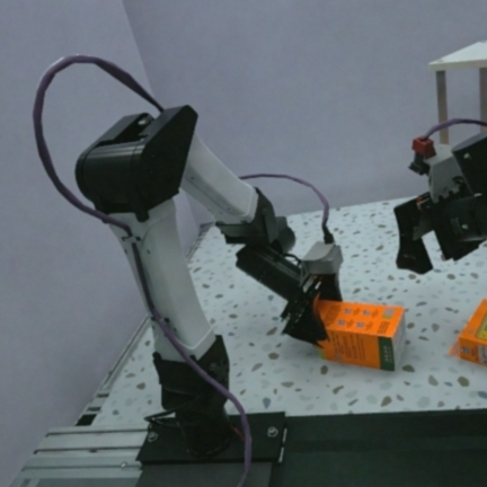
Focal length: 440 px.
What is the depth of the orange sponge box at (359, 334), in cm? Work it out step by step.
Actual span ≈ 12.5 cm
Endpoints: (326, 330), (405, 340)
Span in pixels = √((405 − 326)² + (340 − 330)²) = 80 px
Depth = focal length × actual span ÷ span in pixels = 440 × 12.5 ÷ 80 = 68.8 cm
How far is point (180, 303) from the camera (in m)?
0.52
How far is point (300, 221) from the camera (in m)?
1.21
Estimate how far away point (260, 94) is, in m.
1.15
